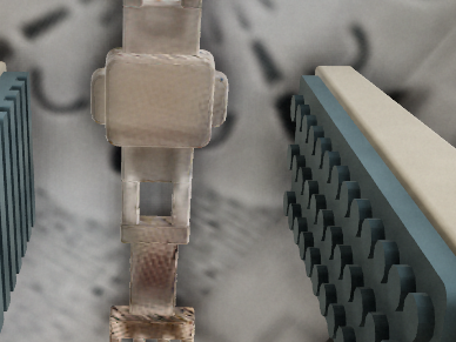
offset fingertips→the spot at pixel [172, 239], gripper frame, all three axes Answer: Estimate: 0.1 in to the right, 0.6 in down and 0.3 in forward.
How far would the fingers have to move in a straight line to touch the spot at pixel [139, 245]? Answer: The spot at pixel [139, 245] is 0.7 in away.
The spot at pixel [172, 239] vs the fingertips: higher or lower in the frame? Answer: In the frame, the spot at pixel [172, 239] appears lower than the fingertips.
